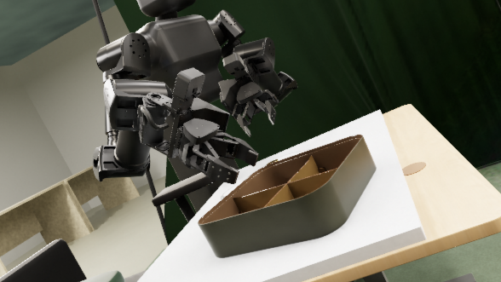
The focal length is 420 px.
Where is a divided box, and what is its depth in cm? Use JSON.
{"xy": [299, 193], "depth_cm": 72.8}
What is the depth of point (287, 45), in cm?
216.0
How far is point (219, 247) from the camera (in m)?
0.676
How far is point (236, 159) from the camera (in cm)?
241.1
